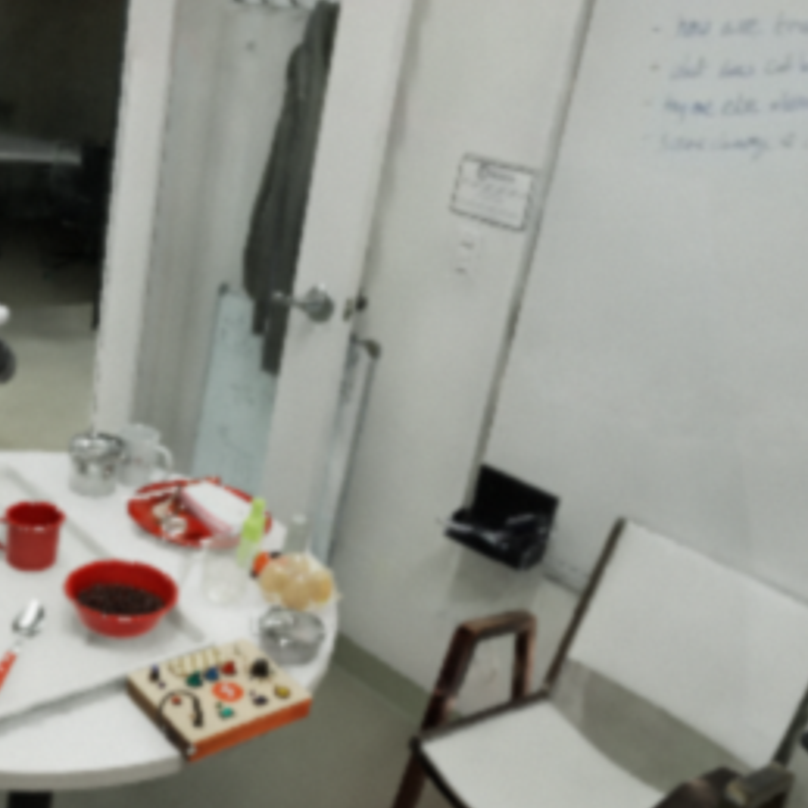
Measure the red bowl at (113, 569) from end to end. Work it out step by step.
Real span ~ 15.8 cm
Edge pixels: (65, 598), (177, 598)
Apparent span = 177 - 65 = 112 px
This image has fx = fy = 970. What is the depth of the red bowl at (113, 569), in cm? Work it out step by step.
Depth = focal length * real span / apparent span = 970 * 15.8 / 112 = 136.8 cm
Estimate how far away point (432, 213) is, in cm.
225.8
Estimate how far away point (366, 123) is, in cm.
218.6
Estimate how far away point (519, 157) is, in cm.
207.9
